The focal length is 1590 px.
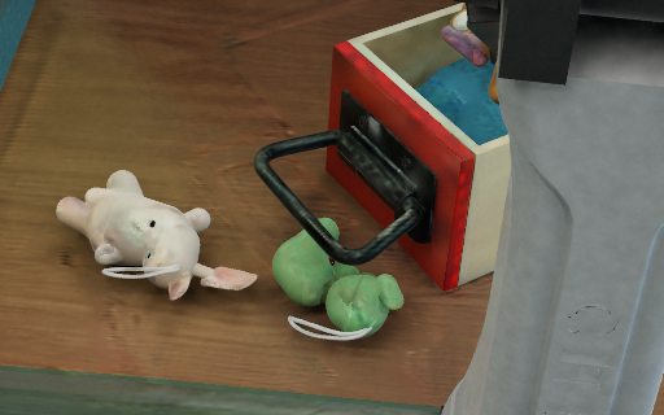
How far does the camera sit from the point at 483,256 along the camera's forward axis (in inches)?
32.38

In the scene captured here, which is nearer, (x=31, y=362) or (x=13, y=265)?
(x=31, y=362)

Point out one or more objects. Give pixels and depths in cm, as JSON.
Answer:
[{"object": "green plush toy", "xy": [304, 266], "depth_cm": 79.2}, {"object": "wooden drawer", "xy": [368, 99], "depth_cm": 82.4}, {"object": "plush bunny toy", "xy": [171, 244], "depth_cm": 79.9}]

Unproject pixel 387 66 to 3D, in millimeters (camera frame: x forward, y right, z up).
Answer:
(825, 29, 73)

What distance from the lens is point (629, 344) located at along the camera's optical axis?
1.359 feet

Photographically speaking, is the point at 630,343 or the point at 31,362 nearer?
the point at 630,343

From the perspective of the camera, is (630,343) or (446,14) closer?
(630,343)

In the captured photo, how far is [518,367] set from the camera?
1.399ft

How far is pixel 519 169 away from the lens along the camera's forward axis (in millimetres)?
380

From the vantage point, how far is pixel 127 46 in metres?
0.977

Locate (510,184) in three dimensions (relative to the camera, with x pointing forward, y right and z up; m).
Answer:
(0.429, 0.048, 0.006)

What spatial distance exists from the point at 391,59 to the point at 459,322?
0.153 metres

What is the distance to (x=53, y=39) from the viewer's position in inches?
38.54

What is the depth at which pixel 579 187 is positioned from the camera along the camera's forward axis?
37.6cm

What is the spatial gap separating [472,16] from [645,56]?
38.5cm

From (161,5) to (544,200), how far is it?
663 mm

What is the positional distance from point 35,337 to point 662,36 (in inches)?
19.03

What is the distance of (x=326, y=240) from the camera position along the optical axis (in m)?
0.779
